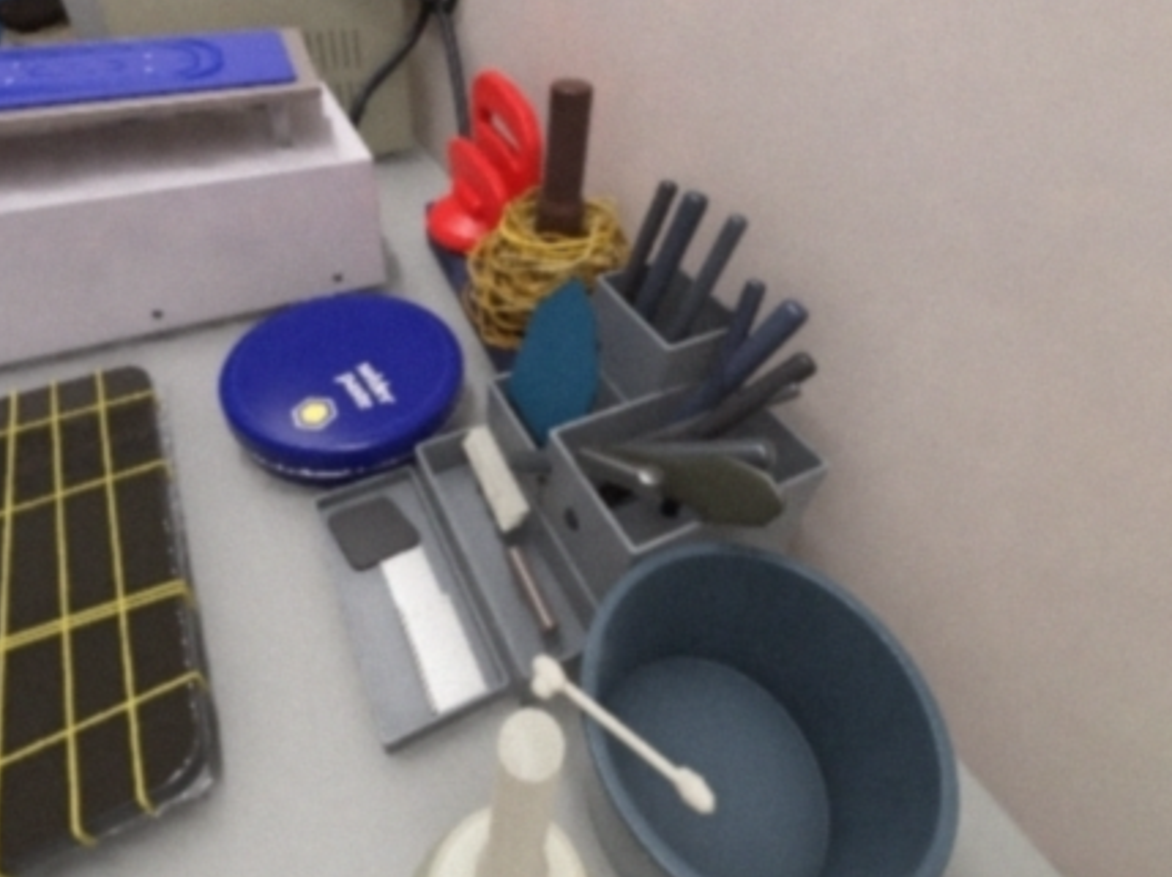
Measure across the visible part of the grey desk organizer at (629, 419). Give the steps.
Actual size ≈ 16.4 cm
Edge pixels: (366, 688), (794, 300)
Size in pixels = √((794 - 366)² + (688 - 300)²) = 578 px
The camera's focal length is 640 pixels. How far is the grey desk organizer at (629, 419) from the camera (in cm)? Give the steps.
Depth = focal length × actual size / size in pixels = 640 × 16.4 / 578 = 18.2 cm
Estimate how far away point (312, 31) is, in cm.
37.5
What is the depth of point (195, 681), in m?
0.168
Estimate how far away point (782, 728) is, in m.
0.180
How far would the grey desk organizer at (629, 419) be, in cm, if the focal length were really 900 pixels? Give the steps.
Depth = focal length × actual size / size in pixels = 900 × 16.4 / 578 = 25.5 cm
